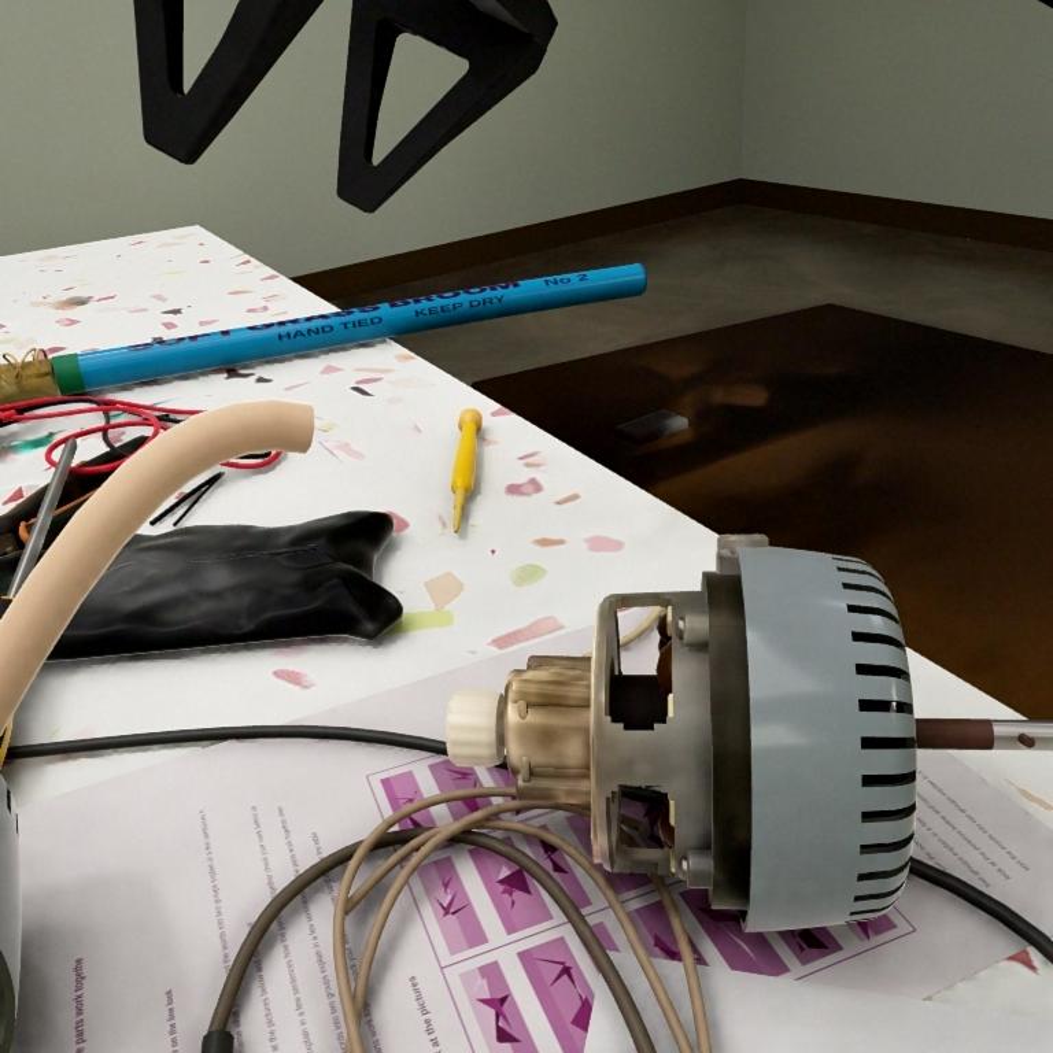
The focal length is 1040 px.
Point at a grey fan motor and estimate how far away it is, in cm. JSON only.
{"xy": [778, 656], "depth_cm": 23.7}
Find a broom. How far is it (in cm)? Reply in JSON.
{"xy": [33, 384], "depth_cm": 68.4}
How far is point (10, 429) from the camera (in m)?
0.659
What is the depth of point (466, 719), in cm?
28.1
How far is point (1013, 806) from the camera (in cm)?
31.7
